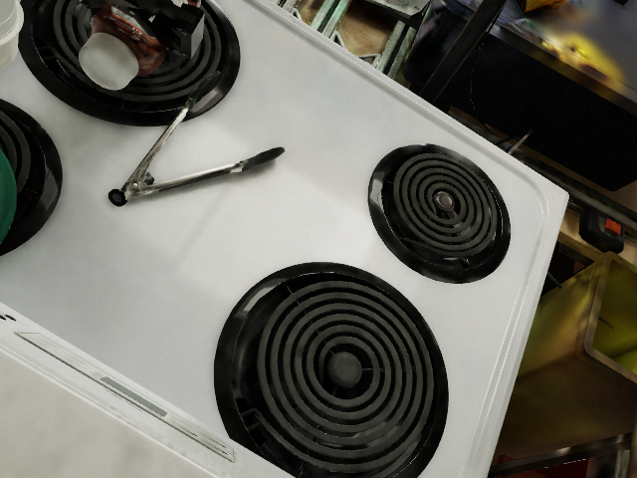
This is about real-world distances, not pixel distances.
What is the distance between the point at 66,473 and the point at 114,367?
0.877 feet

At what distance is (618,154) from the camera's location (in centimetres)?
101.6

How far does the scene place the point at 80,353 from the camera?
42.3 centimetres

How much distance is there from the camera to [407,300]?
685 millimetres

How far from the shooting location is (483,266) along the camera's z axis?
2.407ft

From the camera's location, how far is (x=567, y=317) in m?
0.989

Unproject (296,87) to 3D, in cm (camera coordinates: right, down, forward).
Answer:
(-2.8, -19.0, 77.8)

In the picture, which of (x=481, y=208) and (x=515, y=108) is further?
(x=515, y=108)

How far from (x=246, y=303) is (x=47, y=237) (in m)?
0.197

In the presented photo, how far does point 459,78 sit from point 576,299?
40.9 centimetres

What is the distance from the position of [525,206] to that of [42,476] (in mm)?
666

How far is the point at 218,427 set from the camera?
0.563 m

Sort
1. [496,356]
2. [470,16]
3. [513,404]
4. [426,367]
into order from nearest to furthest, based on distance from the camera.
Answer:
1. [426,367]
2. [496,356]
3. [470,16]
4. [513,404]

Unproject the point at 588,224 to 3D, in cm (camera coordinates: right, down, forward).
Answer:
(44.9, -2.4, 101.6)

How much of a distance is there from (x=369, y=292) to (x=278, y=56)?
333mm

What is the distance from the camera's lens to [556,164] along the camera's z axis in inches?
42.92

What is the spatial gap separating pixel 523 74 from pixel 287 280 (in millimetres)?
556

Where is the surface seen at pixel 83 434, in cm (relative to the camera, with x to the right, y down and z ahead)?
(-11.5, 9.6, 30.7)

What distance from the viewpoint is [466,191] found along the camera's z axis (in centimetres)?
76.9

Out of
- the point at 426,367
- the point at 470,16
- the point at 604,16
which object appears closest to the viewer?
the point at 426,367

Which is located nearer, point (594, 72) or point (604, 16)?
point (594, 72)

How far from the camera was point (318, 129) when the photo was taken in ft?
2.491
